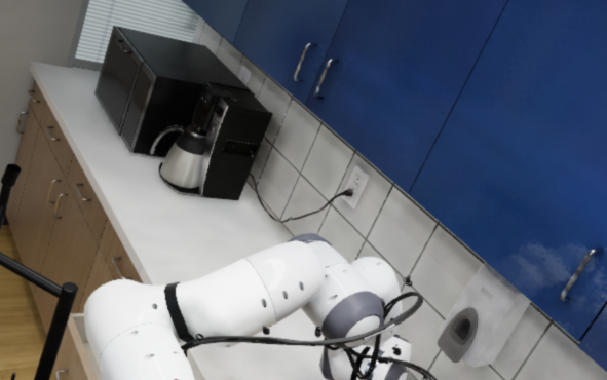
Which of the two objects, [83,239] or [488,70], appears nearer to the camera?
[488,70]

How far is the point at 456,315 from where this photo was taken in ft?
5.206

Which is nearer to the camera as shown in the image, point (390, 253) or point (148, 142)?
point (390, 253)

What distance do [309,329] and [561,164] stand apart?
3.077ft

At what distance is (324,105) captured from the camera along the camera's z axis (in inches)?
63.29

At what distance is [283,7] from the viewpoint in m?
1.768

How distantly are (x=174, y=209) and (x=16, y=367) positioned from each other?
3.041 ft

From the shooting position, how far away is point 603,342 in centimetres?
103.5

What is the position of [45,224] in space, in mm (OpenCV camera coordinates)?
(-1036, 138, 2559)

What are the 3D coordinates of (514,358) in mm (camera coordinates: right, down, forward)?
(514, 412, 1571)

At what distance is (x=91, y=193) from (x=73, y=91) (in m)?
0.655

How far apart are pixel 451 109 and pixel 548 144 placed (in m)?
0.230

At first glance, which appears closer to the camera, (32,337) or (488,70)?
(488,70)

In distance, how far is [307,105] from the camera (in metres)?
1.659

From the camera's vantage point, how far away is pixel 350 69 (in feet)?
5.045

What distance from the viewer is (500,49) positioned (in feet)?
3.985

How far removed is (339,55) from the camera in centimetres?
157.3
